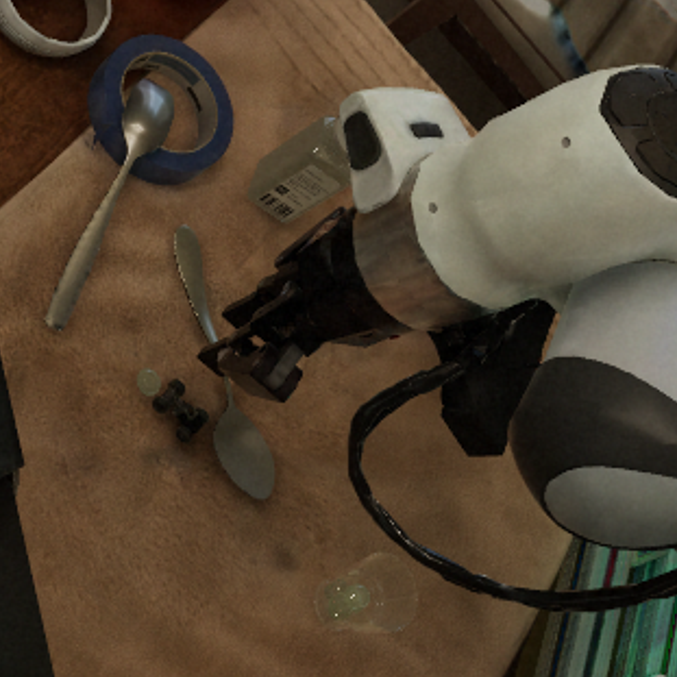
Q1. What's the distance to the metal spoon near x=236, y=438 from the camera position (mm)? Reply in plain English.
A1. Measured from the camera, the metal spoon near x=236, y=438 is 1008 mm away.

Q2. Which of pixel x=301, y=75 and pixel x=66, y=547 is at the front, depth-wise? Reply in plain English.
A2. In this photo, of pixel x=301, y=75 and pixel x=66, y=547, the one closer to the camera is pixel x=66, y=547.

Q3. Using depth, how far is pixel x=66, y=547 from pixel x=88, y=99 (mm)? Reply in plain English.
A3. The distance from pixel x=66, y=547 to pixel x=88, y=99 is 318 mm.

Q4. How far from the metal spoon near x=236, y=438 is pixel x=149, y=127 (mm)? Reply in plain English.
A4. The straight-line distance between pixel x=149, y=127 and the metal spoon near x=236, y=438 is 222 mm.

